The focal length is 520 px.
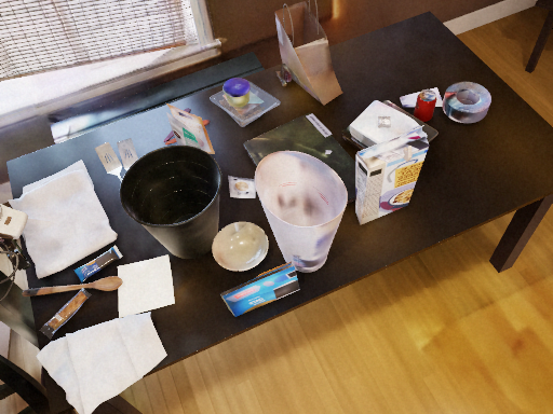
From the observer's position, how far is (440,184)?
1651mm

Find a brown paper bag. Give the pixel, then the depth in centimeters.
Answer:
(309, 36), 187.7 centimeters

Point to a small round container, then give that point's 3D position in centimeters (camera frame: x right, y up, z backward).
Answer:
(232, 87), at (-15.2, 41.4, -179.7)

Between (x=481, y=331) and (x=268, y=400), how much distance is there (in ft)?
3.007

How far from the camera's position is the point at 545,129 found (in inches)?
68.64

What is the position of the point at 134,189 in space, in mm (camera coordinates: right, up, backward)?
(-399, 50, -1456)

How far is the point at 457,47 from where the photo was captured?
6.583ft

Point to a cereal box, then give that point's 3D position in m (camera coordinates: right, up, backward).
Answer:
(386,194), at (0.317, 0.036, -1.498)

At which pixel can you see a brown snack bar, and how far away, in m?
(73, 304), 1.490 m

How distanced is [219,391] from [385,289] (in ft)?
2.706

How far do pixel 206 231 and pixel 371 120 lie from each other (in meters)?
0.688

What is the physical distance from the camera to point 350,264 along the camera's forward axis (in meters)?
1.516

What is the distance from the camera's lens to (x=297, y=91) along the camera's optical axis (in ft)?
6.369

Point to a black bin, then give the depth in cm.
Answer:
[170, 173], 152.8 cm

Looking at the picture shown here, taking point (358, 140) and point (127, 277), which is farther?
point (358, 140)

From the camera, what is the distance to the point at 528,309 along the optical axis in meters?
2.173

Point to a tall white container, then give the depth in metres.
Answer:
[305,191], 1.455 metres

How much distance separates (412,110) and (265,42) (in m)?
1.085

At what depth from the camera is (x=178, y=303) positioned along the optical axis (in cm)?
148.9

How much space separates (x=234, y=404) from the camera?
80.68 inches

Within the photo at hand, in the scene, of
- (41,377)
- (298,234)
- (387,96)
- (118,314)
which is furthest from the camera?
(41,377)

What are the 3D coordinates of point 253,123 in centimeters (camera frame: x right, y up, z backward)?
(-8.4, 30.1, -186.5)

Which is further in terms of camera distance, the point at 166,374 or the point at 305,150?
the point at 166,374
